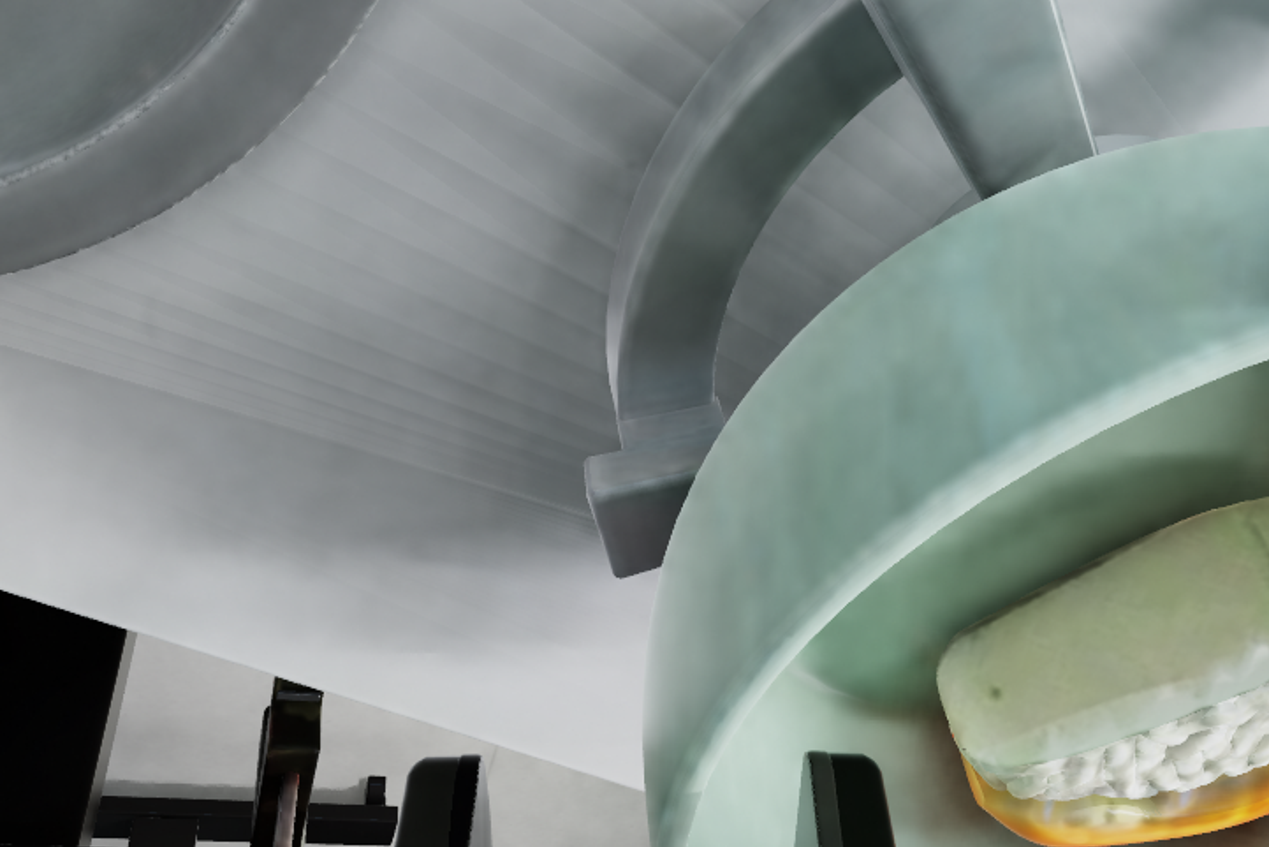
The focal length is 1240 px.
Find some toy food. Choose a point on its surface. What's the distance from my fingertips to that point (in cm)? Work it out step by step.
Where the fingertips would meet: at (643, 812), depth ≈ 12.0 cm
Toy food: at (1157, 680), depth ≈ 14.6 cm
Ahead = object depth - fingertip depth = 14.6 - 12.0 = 2.6 cm
Right of the fingertips ≈ 6.1 cm
Down from the fingertips ≈ -0.7 cm
Distance = √(ahead² + right² + down²) = √(2.6² + 6.1² + (-0.7)²) = 6.7 cm
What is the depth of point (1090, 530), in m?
0.16
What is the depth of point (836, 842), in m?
0.10
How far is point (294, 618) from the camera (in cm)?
20.0
